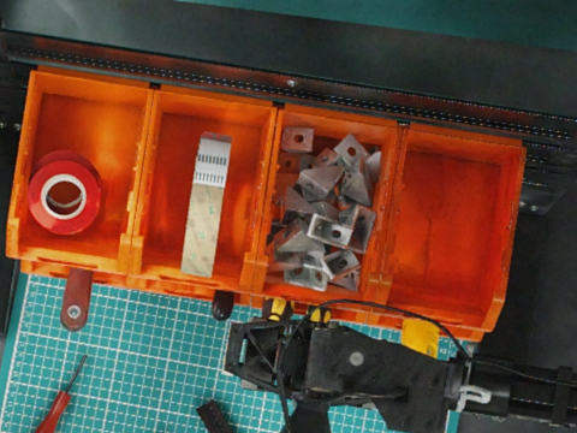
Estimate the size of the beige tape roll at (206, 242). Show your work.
Physical span: about 11.9 cm
Opposite edges: (195, 275), (216, 133)
Span in pixels = sqrt((216 - 195)^2 + (275 - 133)^2) = 144 px
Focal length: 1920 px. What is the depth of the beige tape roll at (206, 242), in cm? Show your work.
Depth = focal length * physical span / span in pixels = 1920 * 11.9 / 144 = 158.7 cm
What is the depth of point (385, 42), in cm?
192.5
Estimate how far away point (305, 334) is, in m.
1.59
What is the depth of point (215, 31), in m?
1.92
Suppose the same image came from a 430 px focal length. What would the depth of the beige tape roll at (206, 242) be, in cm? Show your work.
Depth = focal length * physical span / span in pixels = 430 * 11.9 / 144 = 35.5 cm
